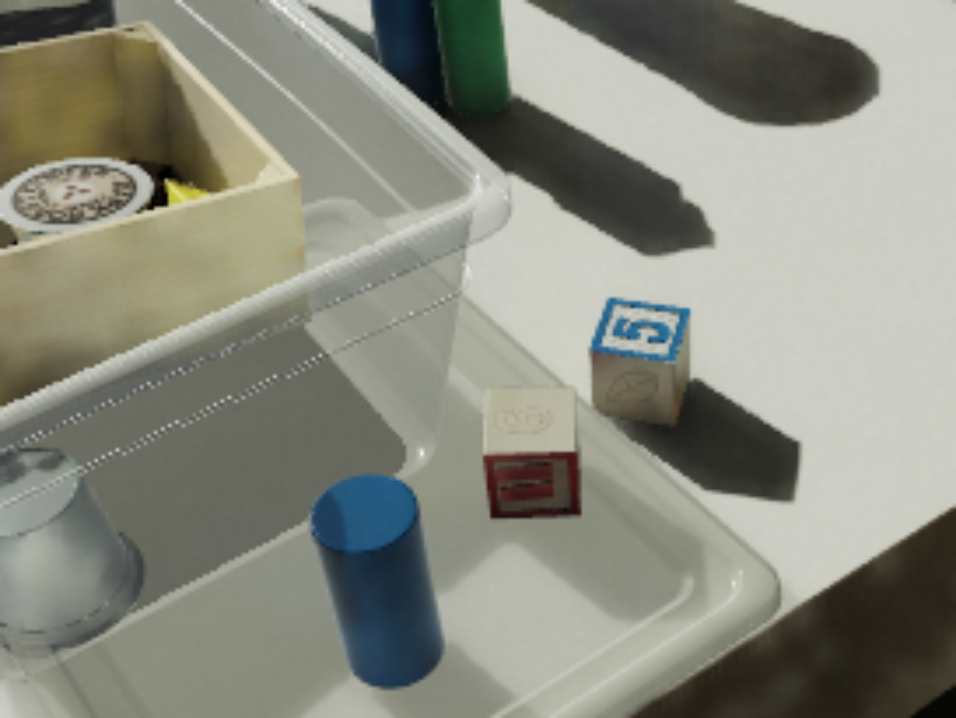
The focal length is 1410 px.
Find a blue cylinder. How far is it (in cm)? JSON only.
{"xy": [376, 520], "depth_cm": 37.7}
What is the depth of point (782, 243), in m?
0.56
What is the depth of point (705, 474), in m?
0.47
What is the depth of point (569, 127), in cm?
62.6
